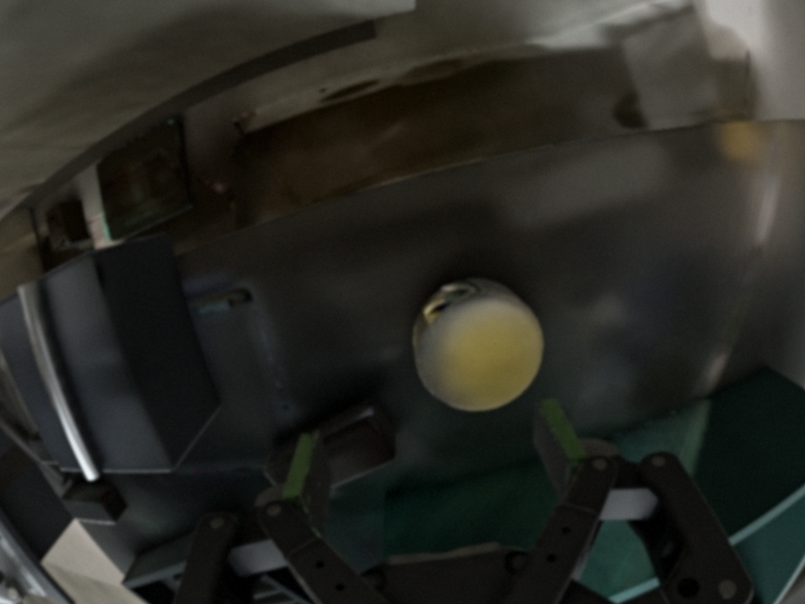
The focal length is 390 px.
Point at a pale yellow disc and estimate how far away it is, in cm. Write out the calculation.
Location: (460, 345)
Edges: (478, 279), (478, 410)
Size in pixels = 410 − 279 = 131 px
Real size ≈ 6.9 cm
Depth = focal length × real size ÷ size in pixels = 390 × 6.9 ÷ 131 = 20.5 cm
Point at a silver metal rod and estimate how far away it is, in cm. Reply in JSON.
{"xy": [57, 376], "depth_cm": 13.4}
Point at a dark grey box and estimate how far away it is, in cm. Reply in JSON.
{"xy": [122, 401], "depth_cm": 14.7}
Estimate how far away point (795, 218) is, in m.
0.207
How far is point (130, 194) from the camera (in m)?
0.827
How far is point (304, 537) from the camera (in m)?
0.091
